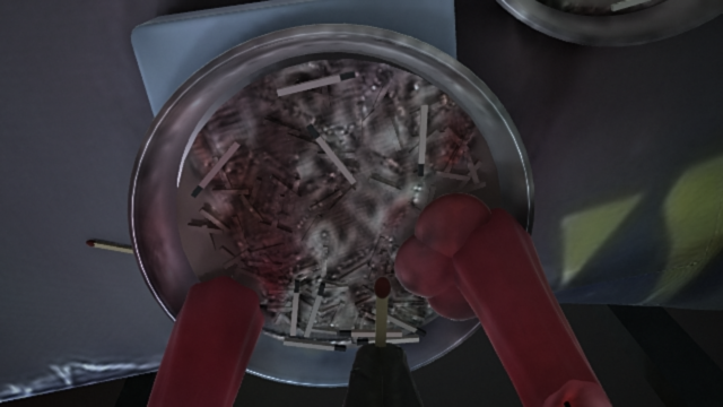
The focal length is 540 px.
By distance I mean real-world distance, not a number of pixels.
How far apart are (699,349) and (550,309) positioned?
430 mm

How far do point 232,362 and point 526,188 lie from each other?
0.387ft

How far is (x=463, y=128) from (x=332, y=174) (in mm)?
50

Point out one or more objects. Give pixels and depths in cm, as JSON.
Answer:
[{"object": "burnt match", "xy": [421, 139], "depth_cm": 18.5}, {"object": "wooden match", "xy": [381, 291], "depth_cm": 9.1}, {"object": "red rod", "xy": [228, 310], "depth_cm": 19.2}]

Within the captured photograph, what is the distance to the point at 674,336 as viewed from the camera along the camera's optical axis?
510 mm

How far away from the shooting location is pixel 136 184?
0.180 meters

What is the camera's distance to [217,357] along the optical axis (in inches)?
6.84

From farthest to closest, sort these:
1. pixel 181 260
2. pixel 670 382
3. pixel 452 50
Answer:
pixel 670 382
pixel 181 260
pixel 452 50

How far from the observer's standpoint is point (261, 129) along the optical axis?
0.187 metres

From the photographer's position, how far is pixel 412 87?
7.28 inches

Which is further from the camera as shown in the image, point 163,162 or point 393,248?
point 393,248

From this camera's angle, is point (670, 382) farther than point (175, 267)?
Yes

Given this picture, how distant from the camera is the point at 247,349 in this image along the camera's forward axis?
0.634ft

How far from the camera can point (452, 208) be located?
0.191 m

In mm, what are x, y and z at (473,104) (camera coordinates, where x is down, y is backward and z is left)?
(-34, -185, -39)

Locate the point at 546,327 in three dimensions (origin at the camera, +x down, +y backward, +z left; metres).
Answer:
(0.034, -0.149, -0.051)

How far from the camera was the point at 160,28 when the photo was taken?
180 mm

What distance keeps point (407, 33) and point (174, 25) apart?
7.9 cm
